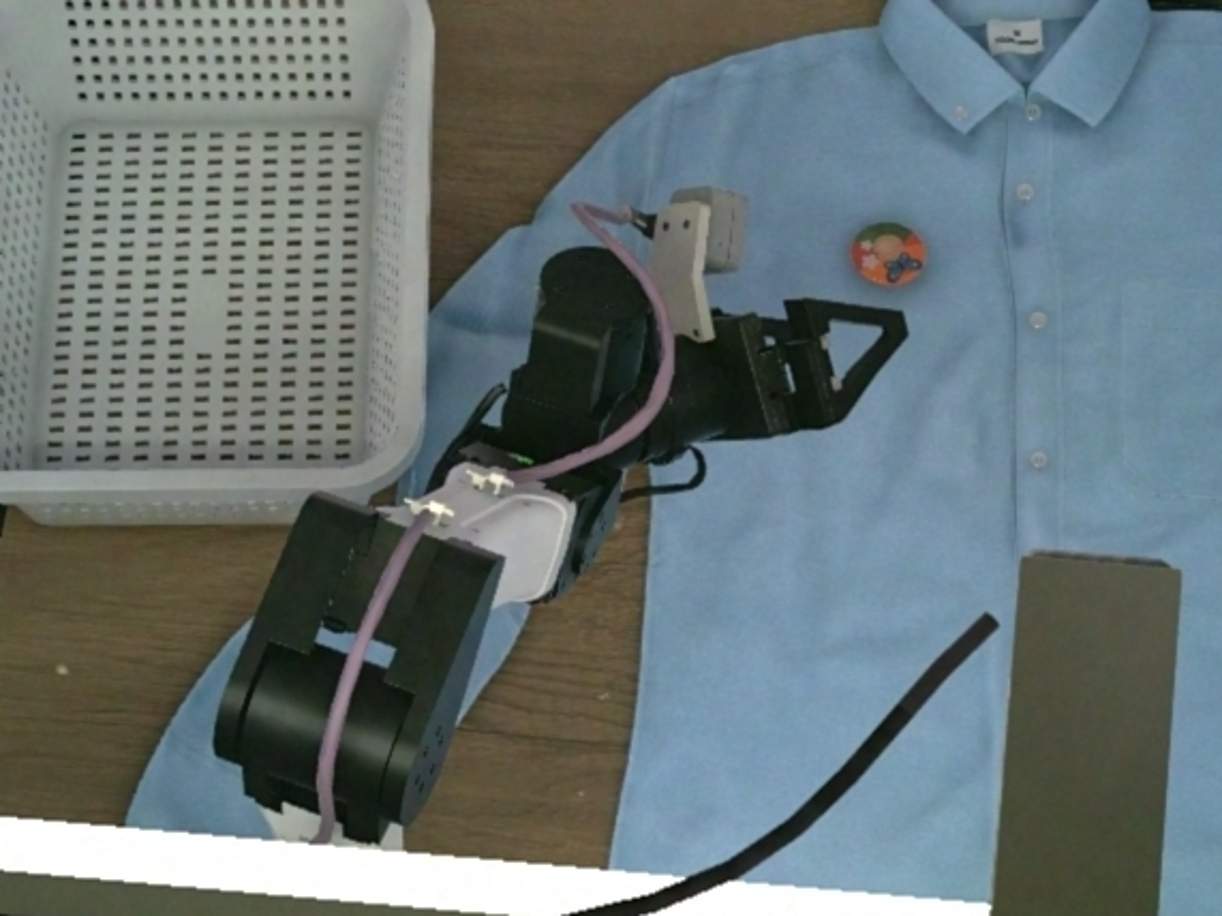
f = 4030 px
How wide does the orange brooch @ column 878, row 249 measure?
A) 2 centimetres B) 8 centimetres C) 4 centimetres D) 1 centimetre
C
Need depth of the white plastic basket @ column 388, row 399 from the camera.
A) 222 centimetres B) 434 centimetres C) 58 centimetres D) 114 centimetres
A
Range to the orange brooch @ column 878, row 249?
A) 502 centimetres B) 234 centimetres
B
